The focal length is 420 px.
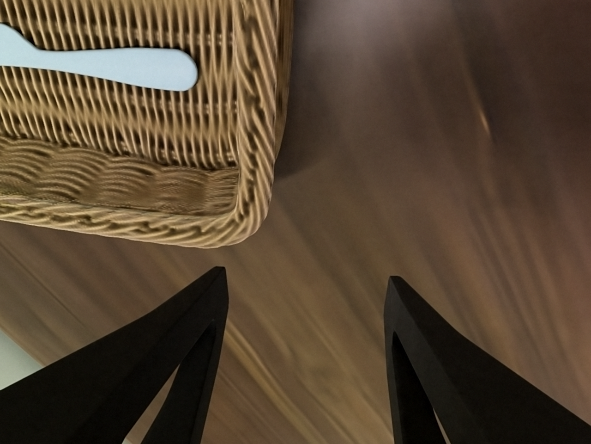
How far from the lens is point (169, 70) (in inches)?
8.62

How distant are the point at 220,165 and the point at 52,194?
0.090 m

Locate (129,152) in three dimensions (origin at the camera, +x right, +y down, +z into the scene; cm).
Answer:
(-10.0, -4.1, 25.5)

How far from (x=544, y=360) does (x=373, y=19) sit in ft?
0.823

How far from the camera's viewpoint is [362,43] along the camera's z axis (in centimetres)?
20.6

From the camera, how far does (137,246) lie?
0.312 metres

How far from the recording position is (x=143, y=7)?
8.35 inches

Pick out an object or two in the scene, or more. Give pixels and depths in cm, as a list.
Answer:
- light blue knife (180,70): 21.8 cm

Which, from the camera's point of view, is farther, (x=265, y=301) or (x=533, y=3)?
(x=265, y=301)

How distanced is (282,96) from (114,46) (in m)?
0.098

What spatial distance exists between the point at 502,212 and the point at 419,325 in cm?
18.4

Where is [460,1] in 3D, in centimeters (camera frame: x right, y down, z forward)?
(7.3, -9.8, 18.9)

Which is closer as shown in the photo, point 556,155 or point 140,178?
point 556,155

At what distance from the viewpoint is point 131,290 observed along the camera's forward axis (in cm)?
33.9

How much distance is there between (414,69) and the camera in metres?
0.208

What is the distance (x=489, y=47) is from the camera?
0.197 metres

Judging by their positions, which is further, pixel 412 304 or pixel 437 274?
pixel 437 274

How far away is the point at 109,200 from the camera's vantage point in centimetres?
22.3
